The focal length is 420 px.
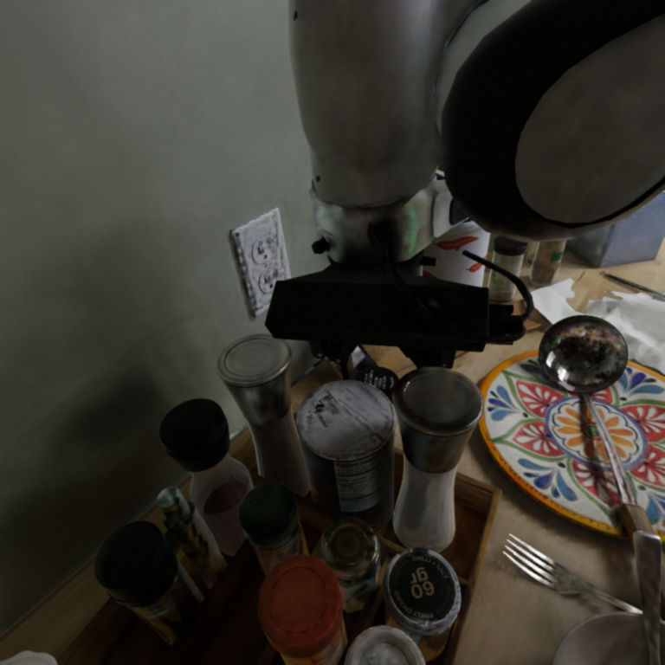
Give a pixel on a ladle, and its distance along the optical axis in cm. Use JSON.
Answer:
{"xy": [574, 353], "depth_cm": 55.7}

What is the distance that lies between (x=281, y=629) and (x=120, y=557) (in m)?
0.12

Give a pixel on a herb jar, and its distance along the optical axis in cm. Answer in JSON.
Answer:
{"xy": [277, 530], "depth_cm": 32.2}

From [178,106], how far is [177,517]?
325 mm

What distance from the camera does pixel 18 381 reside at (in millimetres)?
325

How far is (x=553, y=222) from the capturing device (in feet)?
0.56

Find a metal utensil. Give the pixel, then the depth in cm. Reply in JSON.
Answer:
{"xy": [649, 558], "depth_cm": 32.0}

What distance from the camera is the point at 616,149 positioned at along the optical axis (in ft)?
0.49

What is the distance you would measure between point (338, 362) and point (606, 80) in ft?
1.01

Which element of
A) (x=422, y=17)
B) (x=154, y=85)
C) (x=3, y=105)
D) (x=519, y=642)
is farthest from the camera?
(x=519, y=642)

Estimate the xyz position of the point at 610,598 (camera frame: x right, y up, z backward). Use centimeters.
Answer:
(23.5, -22.5, -35.2)

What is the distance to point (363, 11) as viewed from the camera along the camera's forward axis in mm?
200

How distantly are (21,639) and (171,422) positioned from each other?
270 millimetres

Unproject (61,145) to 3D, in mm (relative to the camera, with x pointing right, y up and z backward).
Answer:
(-190, 131, -291)

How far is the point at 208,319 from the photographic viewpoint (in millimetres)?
447

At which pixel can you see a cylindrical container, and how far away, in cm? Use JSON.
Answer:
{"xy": [336, 458], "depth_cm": 32.6}

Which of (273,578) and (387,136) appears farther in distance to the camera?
(273,578)

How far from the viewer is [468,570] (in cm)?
38.1

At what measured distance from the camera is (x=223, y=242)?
1.398 ft

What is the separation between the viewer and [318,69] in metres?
0.22

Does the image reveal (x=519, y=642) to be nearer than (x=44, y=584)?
Yes
